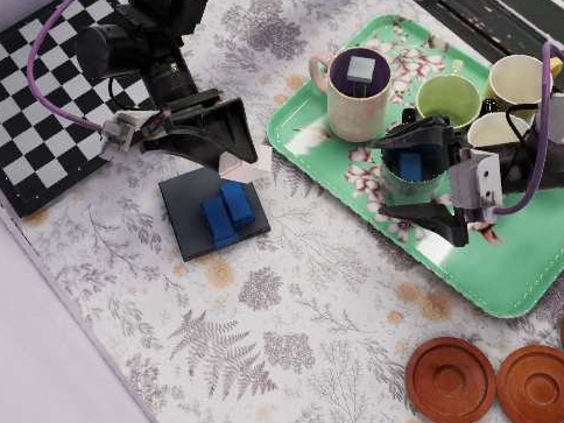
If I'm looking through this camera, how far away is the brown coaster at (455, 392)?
I'd estimate 86.0 centimetres.

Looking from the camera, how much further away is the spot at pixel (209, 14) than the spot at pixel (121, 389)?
My estimate is 27.6 centimetres.

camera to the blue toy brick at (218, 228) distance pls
Close to 94.2 centimetres.

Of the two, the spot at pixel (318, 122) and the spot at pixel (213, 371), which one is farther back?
The more distant is the spot at pixel (318, 122).

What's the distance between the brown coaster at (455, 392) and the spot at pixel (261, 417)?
Estimated: 24.1 centimetres.

